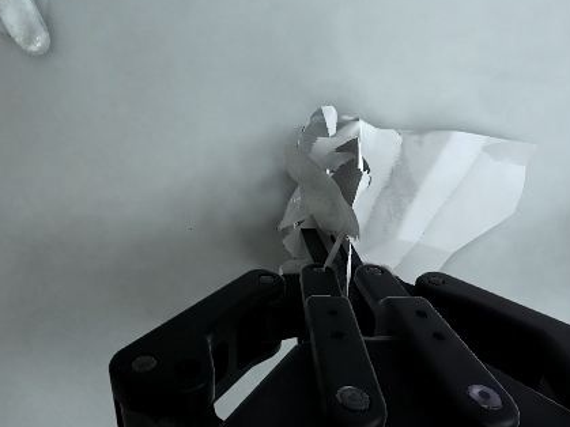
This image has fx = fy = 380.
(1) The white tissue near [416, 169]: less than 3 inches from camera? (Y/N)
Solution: N
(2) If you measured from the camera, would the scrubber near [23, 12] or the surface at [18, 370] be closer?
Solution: The scrubber near [23, 12]
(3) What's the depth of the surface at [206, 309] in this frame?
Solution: 3.9 inches
